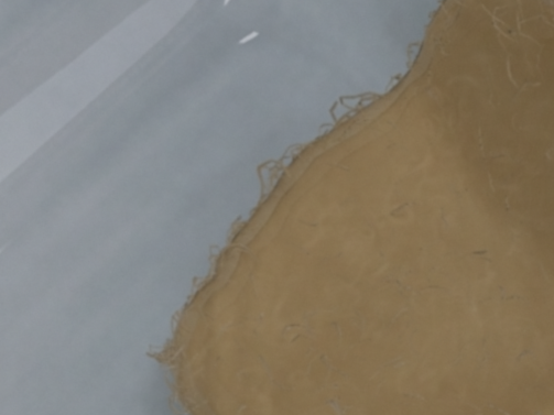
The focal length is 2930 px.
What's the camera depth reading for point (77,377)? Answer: 47.3 cm
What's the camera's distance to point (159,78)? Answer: 50.1 cm
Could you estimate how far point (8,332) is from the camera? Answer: 47.6 cm
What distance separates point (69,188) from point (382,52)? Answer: 6.0 cm
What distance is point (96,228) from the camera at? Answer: 48.7 cm
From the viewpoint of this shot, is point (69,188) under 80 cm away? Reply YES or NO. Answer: YES
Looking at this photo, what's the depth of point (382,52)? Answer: 50.5 cm
